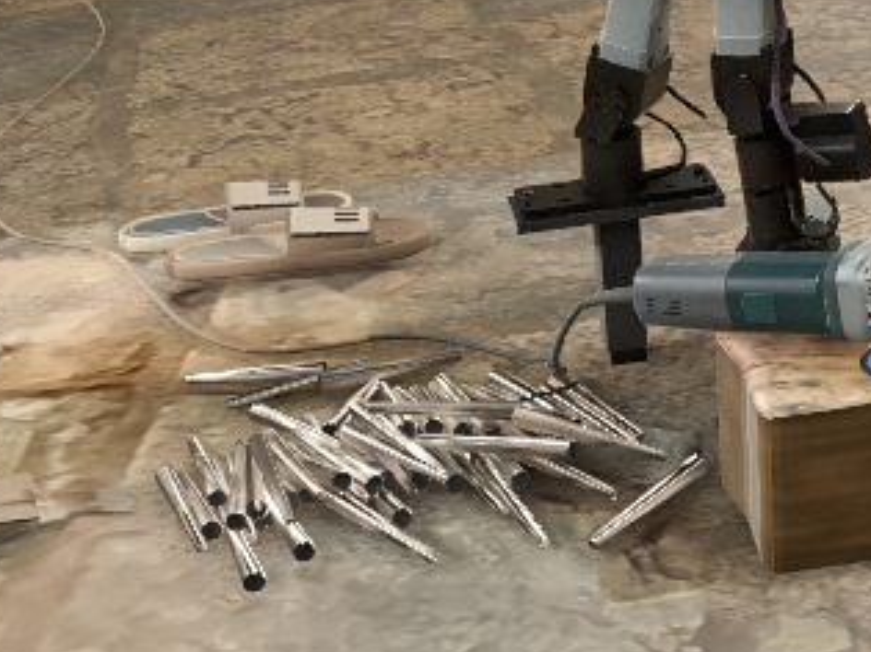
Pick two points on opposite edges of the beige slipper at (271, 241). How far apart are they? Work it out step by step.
Actual size ≈ 33.9 cm
Edge pixels: (166, 252), (431, 226)
Size in the image = √((431 - 166)² + (252 - 226)²) = 266 px
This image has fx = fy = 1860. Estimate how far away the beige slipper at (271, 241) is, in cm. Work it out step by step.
Distance from the camera = focal length · actual size / size in the image = 1860 · 33.9 / 266 = 237.0 cm
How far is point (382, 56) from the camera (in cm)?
311.7
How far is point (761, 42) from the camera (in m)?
1.695
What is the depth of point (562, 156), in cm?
258.0
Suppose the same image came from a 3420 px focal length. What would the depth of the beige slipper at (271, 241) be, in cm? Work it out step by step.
Distance from the camera = focal length · actual size / size in the image = 3420 · 33.9 / 266 = 435.9 cm
